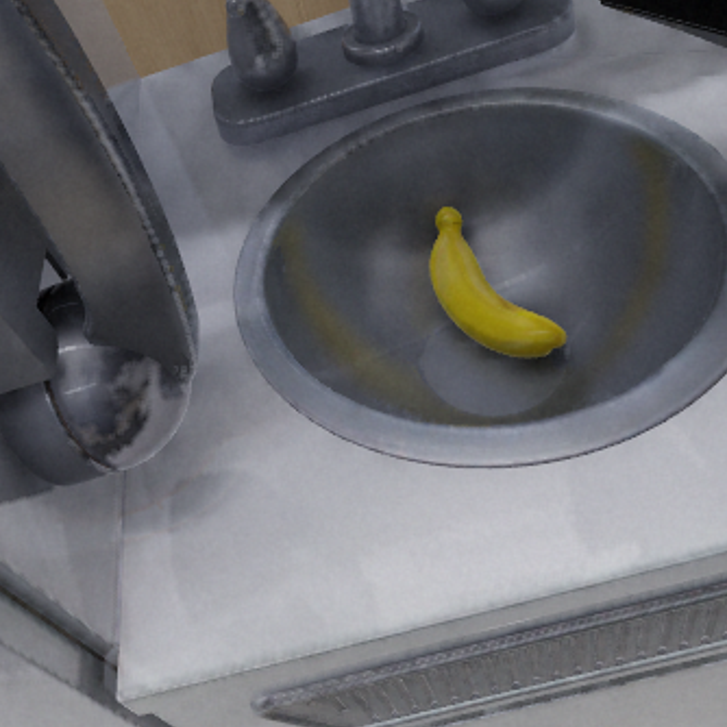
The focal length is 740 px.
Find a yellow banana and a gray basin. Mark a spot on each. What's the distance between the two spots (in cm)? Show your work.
Yellow banana: at (490, 323), depth ≈ 26.3 cm
Gray basin: at (632, 301), depth ≈ 25.4 cm
Offset in the image plane ≈ 4.7 cm
Depth offset = 26.3 − 25.4 = 0.9 cm
Total distance = √(offset in the image plane² + depth offset²) = √(4.7² + 0.9²) = 4.8 cm
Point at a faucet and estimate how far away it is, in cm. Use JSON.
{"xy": [442, 55], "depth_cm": 29.1}
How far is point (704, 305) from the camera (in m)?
0.211
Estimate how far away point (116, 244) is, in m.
0.137
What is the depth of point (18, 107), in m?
0.116
